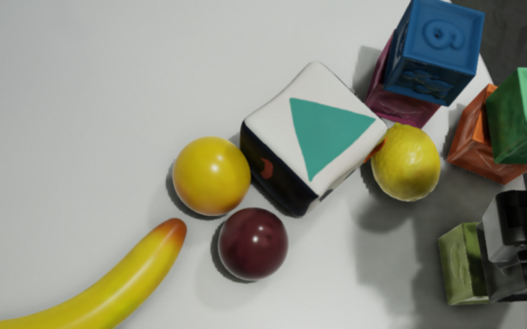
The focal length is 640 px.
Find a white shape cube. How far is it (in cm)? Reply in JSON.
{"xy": [306, 155], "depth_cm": 44.8}
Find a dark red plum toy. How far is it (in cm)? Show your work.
Location: (265, 248)
Opposite edges: (253, 206), (253, 280)
Apparent size = 280 - 206 = 74 px
Real size ≈ 5.4 cm
Depth = focal length * real size / apparent size = 640 * 5.4 / 74 = 46.7 cm
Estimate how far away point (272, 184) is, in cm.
49.5
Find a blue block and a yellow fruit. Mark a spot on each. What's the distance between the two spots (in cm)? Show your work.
Blue block: pixel (418, 50), depth ≈ 45.7 cm
Yellow fruit: pixel (419, 158), depth ≈ 48.5 cm
Difference across the image ≈ 7.8 cm
Depth difference = 48.5 - 45.7 = 2.8 cm
Total distance = sqrt(difference across the image^2 + depth difference^2) = sqrt(7.8^2 + 2.8^2) = 8.3 cm
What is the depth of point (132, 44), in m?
0.55
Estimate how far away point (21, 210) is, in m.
0.50
